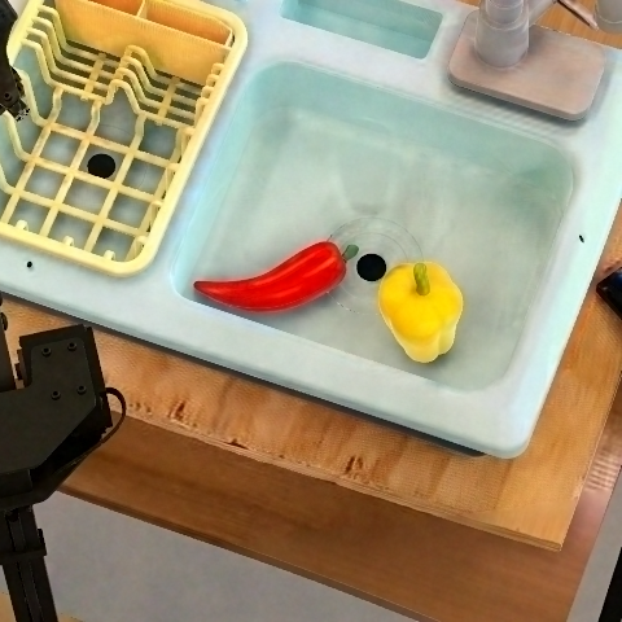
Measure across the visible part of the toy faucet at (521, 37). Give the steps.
Actual size ~ 8.5 cm
Opposite edges: (465, 20), (604, 63)
Size in pixels = sqrt((604 - 465)**2 + (63 - 20)**2) = 145 px
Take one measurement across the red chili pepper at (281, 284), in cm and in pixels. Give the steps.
Actual size ~ 2.5 cm
Opposite edges: (276, 267), (289, 308)
Size in pixels = sqrt((289 - 276)**2 + (308 - 267)**2) = 43 px
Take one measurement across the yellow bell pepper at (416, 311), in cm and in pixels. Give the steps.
Actual size ~ 4.4 cm
Opposite edges: (390, 328), (456, 286)
Size in pixels = sqrt((456 - 390)**2 + (328 - 286)**2) = 78 px
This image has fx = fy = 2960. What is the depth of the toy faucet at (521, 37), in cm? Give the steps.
Depth = focal length * actual size / size in pixels = 2960 * 8.5 / 145 = 173.5 cm
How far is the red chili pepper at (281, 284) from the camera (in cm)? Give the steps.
Depth = focal length * actual size / size in pixels = 2960 * 2.5 / 43 = 172.1 cm
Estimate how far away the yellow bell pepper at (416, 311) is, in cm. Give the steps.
Depth = focal length * actual size / size in pixels = 2960 * 4.4 / 78 = 167.0 cm
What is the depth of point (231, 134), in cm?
173.7
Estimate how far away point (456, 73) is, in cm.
172.0
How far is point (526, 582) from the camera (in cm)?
169.7
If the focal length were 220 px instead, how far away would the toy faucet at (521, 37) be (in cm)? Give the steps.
Depth = focal length * actual size / size in pixels = 220 * 8.5 / 145 = 12.9 cm
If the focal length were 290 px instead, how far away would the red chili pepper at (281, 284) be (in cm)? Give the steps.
Depth = focal length * actual size / size in pixels = 290 * 2.5 / 43 = 16.9 cm
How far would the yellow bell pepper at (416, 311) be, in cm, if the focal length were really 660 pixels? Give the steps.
Depth = focal length * actual size / size in pixels = 660 * 4.4 / 78 = 37.2 cm
